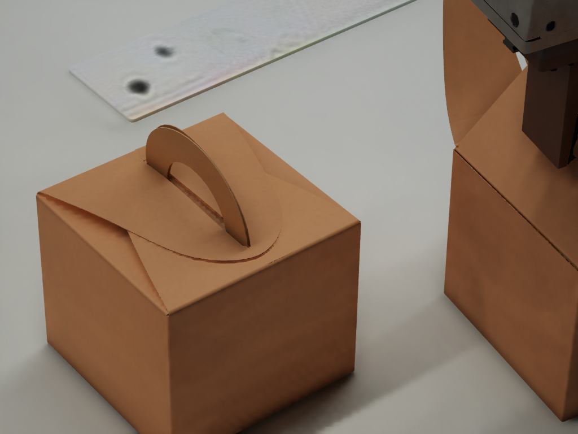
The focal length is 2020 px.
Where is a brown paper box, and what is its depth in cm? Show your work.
Pixel: (163, 233)
Endpoints: (134, 150), (273, 413)
Size in pixels = √((273 - 134)² + (413 - 150)²) = 297 px
Physical size ≈ 12.4 cm
Depth = focal length × physical size / size in pixels = 2020 × 12.4 / 297 = 84.3 cm
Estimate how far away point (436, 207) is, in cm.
95.4
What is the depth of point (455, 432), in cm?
83.7
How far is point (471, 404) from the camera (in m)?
0.850
